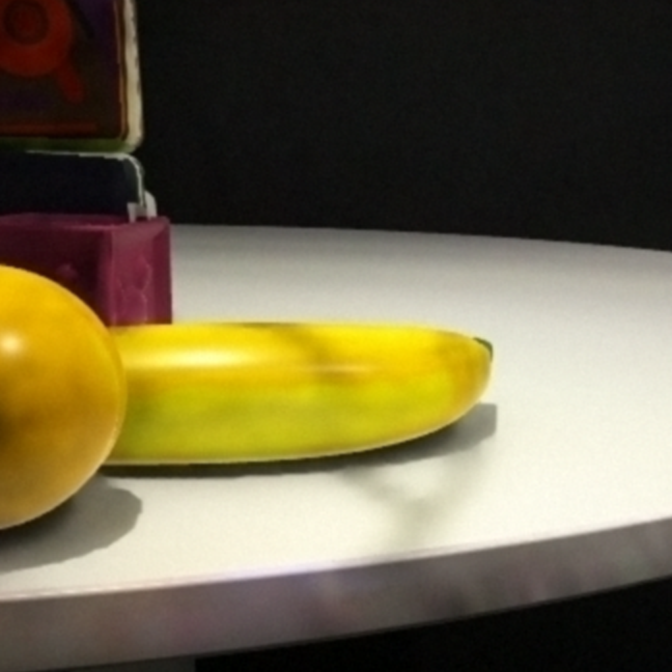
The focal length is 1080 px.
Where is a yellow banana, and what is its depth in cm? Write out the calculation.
Location: (447, 373)
Opposite edges: (297, 322), (297, 457)
Size in the image = 457 - 322 = 135 px
Actual size ~ 3.4 cm
Distance = focal length * actual size / size in the image = 1080 * 3.4 / 135 = 27.2 cm
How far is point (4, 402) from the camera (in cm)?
19.6
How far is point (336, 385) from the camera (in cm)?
26.7
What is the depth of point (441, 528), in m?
0.23
